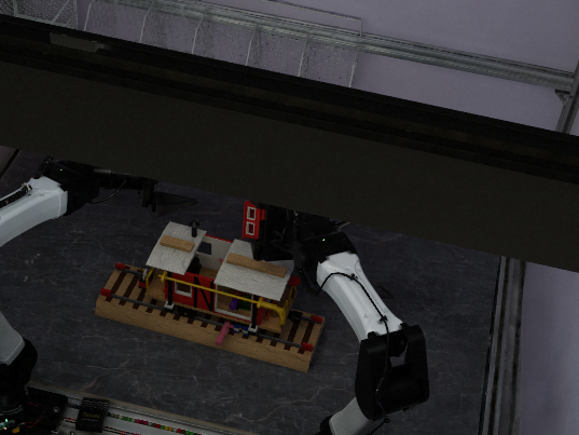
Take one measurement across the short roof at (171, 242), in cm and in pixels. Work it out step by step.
Actual size ≈ 7.9 cm
Edges: (159, 236), (195, 254)
Size in the image = √((195 - 159)² + (254 - 236)²) = 40 px
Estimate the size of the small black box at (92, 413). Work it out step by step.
Actual size ≈ 4.9 cm
Edges: (78, 412), (106, 415)
Size in the image = √((106 - 78)² + (415 - 412)²) = 28 px
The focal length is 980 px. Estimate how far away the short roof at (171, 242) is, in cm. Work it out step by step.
Depth = focal length · actual size / size in the image = 980 · 7.9 / 40 = 193.6 cm
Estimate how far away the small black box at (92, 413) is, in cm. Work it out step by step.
Depth = focal length · actual size / size in the image = 980 · 4.9 / 28 = 171.5 cm
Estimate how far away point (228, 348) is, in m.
1.886
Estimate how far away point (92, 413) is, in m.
1.737
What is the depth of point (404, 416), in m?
1.833
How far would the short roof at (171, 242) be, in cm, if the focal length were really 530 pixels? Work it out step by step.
Depth = focal length · actual size / size in the image = 530 · 7.9 / 40 = 104.7 cm
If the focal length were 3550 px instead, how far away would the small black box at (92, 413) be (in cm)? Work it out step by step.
Depth = focal length · actual size / size in the image = 3550 · 4.9 / 28 = 621.2 cm
